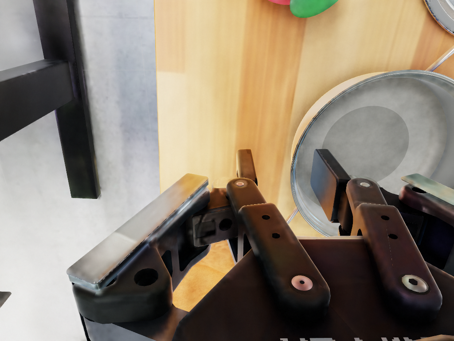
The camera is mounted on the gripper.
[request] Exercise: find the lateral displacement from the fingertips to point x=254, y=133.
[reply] left: 1.2 cm
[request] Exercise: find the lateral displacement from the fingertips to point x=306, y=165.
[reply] right: 2.0 cm
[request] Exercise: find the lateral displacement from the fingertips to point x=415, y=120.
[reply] right: 7.9 cm
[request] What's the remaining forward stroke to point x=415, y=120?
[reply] around 2.2 cm
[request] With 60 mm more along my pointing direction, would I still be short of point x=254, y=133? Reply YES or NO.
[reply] NO
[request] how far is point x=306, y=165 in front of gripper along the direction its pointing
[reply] around 2.2 cm
